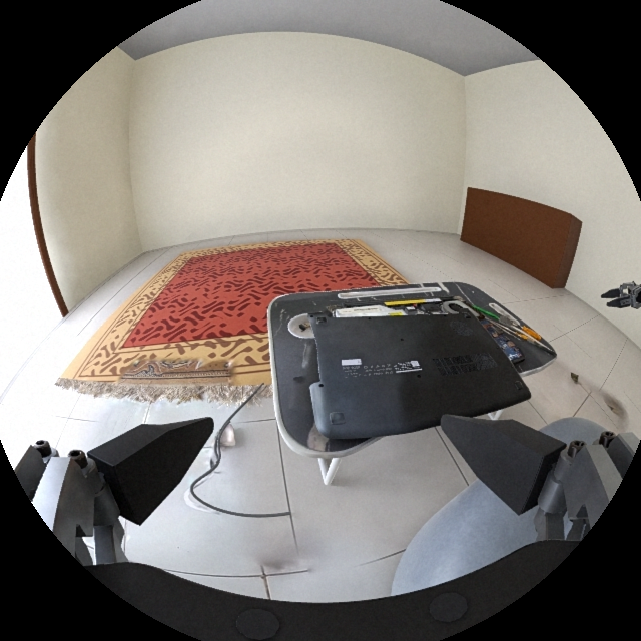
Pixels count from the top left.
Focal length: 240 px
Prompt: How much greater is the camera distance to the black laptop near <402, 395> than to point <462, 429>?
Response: 20.4 centimeters

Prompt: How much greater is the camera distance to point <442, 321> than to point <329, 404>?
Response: 14.3 centimeters

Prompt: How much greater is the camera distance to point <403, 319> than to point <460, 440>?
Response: 34.0 centimeters

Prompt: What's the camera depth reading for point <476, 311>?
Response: 47.0 centimeters

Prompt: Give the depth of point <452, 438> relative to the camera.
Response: 7.9 centimeters

